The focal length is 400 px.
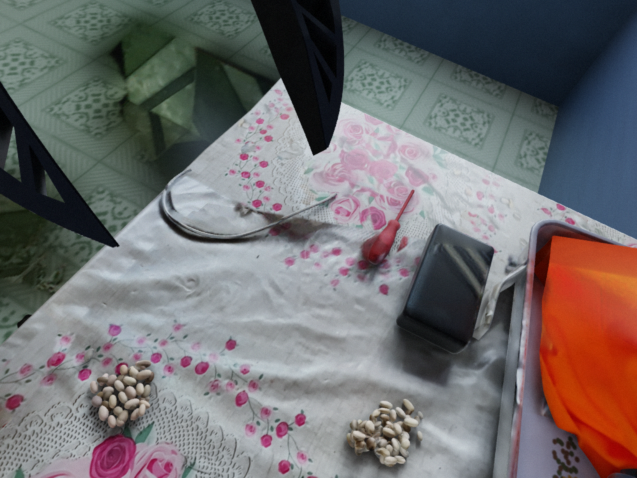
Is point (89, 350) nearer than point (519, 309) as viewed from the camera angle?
Yes

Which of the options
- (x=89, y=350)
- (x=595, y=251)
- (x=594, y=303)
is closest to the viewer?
(x=89, y=350)

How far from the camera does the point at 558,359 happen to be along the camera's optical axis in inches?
14.50

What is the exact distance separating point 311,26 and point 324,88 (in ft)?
0.073

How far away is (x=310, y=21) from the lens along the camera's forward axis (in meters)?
0.143

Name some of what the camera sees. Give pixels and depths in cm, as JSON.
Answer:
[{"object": "black rectangular case", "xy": [443, 289], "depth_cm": 40.3}, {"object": "shallow rectangular tray", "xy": [509, 468], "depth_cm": 30.0}, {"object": "red screwdriver", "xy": [376, 256], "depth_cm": 42.9}, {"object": "grey cord", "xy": [167, 187], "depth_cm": 45.8}]

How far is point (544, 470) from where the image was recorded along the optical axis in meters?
0.344

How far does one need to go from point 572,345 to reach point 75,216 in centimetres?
41.1

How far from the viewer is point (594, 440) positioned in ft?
1.160

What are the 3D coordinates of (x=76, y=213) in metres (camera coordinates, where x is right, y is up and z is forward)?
(-0.067, 0.007, 0.110)

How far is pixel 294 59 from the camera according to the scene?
5.92 inches

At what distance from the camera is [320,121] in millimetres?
149

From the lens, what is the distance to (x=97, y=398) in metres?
0.329

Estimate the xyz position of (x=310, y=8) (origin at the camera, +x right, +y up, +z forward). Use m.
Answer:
(-0.003, 0.090, 0.155)

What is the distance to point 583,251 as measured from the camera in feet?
1.396

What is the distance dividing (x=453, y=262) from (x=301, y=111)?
314 mm

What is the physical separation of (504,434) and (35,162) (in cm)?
38.4

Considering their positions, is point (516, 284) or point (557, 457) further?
point (516, 284)
